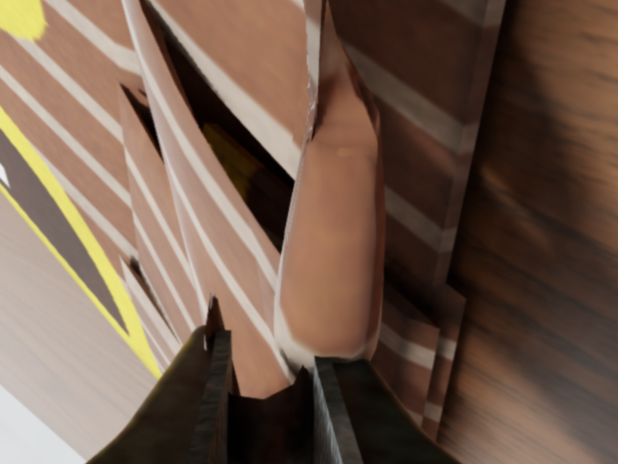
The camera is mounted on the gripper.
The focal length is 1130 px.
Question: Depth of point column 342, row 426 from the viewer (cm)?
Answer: 10.5

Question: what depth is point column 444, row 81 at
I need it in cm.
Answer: 15.6

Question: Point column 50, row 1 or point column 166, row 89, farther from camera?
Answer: point column 50, row 1

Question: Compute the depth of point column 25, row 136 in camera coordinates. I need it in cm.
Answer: 29.9

